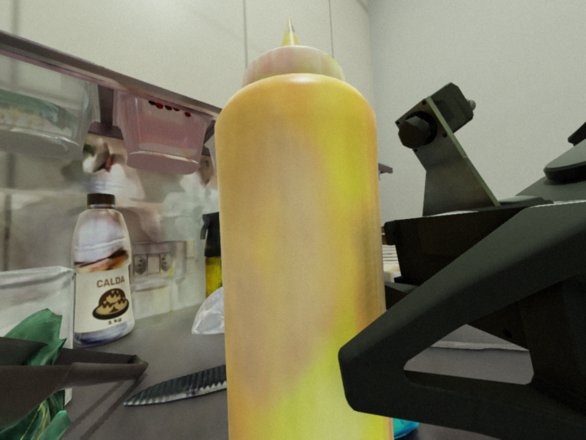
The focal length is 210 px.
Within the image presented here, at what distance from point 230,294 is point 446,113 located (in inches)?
5.70

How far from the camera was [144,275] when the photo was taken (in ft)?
1.481

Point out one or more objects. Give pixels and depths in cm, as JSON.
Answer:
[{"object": "black serrated knife", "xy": [197, 386], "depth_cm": 23.2}, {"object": "table knife", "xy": [471, 344], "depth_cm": 28.8}, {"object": "white topping bottle", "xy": [111, 243], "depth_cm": 36.0}]

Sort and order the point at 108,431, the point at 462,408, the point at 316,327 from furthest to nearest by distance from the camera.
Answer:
the point at 108,431 > the point at 316,327 > the point at 462,408

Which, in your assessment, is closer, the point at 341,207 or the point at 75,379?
the point at 341,207

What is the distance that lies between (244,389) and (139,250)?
1.568 ft

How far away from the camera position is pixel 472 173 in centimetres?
11.2

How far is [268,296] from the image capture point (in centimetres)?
7.7

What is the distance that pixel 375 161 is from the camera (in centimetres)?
9.5

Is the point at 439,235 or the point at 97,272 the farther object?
the point at 97,272

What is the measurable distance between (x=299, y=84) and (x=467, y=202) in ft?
0.360

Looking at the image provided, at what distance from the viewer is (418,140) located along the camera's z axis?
0.121 metres

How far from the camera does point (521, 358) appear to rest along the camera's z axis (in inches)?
10.11

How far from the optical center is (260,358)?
0.255 feet

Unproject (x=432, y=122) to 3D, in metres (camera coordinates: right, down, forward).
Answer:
(0.078, -0.055, 0.119)

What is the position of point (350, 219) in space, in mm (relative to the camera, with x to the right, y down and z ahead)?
(22, 0, 80)

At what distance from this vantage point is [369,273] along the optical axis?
0.276ft
